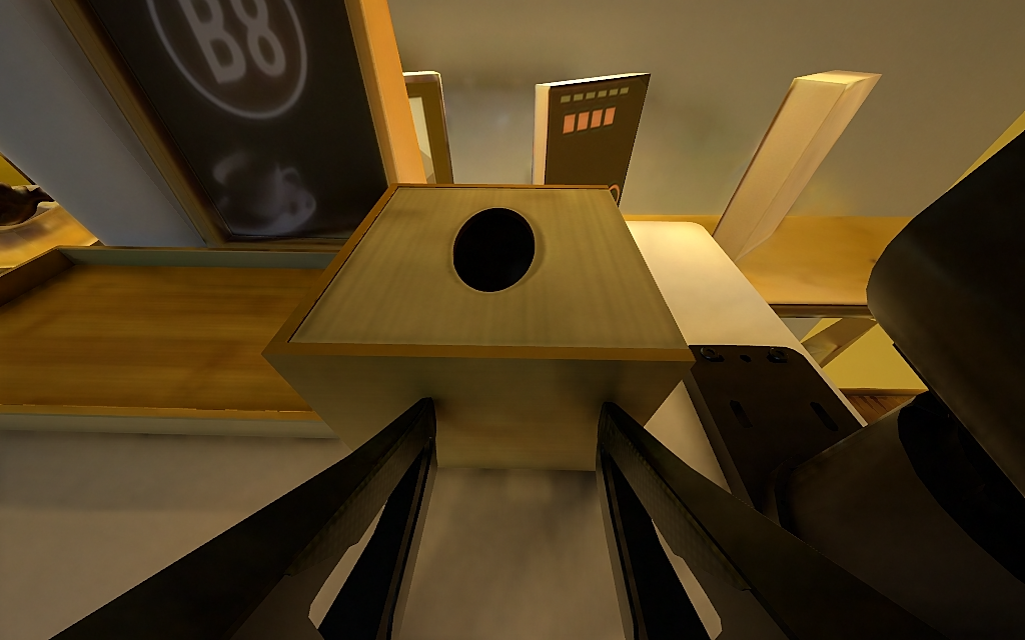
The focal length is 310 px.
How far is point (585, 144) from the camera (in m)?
0.367
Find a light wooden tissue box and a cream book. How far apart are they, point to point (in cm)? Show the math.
Light wooden tissue box: at (570, 285), depth ≈ 10.5 cm
Cream book: at (777, 175), depth ≈ 37.3 cm
Gap across the image ≈ 33.9 cm
Depth gap = 37.3 − 10.5 = 26.8 cm
Straight-line distance = √(gap across the image² + depth gap²) = √(33.9² + 26.8²) = 43.2 cm
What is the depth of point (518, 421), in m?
0.109
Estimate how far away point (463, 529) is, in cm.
12.6
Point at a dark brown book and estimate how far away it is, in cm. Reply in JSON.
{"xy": [585, 136], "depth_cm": 36.0}
